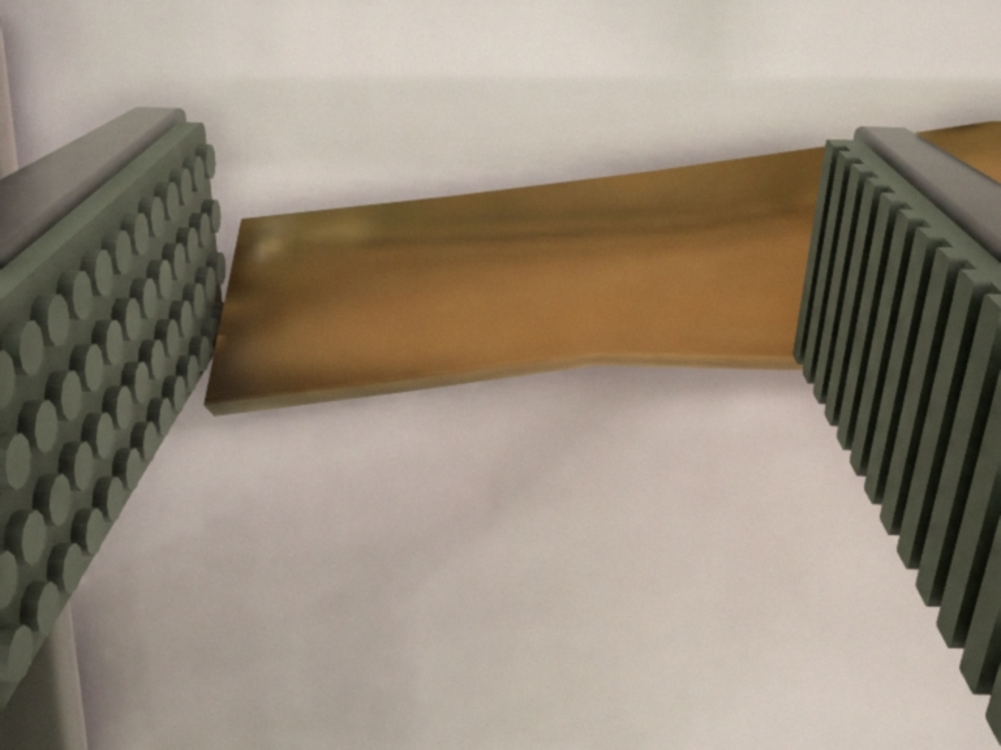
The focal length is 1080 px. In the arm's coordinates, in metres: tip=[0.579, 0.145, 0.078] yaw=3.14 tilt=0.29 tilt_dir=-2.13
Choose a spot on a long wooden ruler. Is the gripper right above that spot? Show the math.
Long wooden ruler: pixel (591, 244)
Spot straight below the gripper: (507, 228)
Offset right in the picture ≈ 0.008 m
Offset up in the picture ≈ -0.001 m
Picture right, in the arm's axes = (cos(yaw), sin(yaw)) = (cos(3.14), sin(3.14)) = (-1.000, 0.002)
Picture up, in the arm's axes = (-sin(yaw), cos(yaw)) = (-0.002, -1.000)
Move = offset right * picture right + offset up * picture up = 0.008 * (-1.000, 0.002) + (-0.001) * (-0.002, -1.000) = (-0.008, 0.001) m
Goal = tip + move = (0.579, 0.145) + (-0.008, 0.001) = (0.571, 0.146) m
Distance to move = sqrt((-0.008)^2 + 0.001^2) = 0.008 m
Lined up (within 0.02 m)? 0.008 < 0.02, so yes
